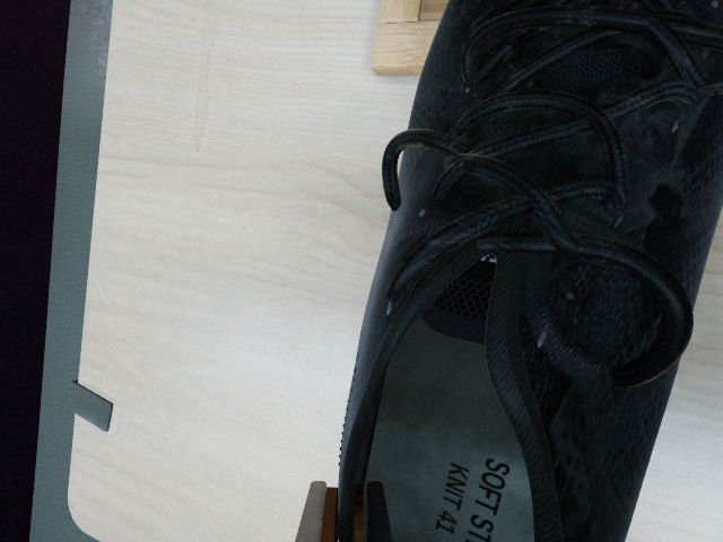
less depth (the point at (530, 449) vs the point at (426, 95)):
the point at (530, 449)
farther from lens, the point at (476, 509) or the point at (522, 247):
the point at (476, 509)
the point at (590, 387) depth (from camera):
8 cm
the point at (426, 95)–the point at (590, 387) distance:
10 cm
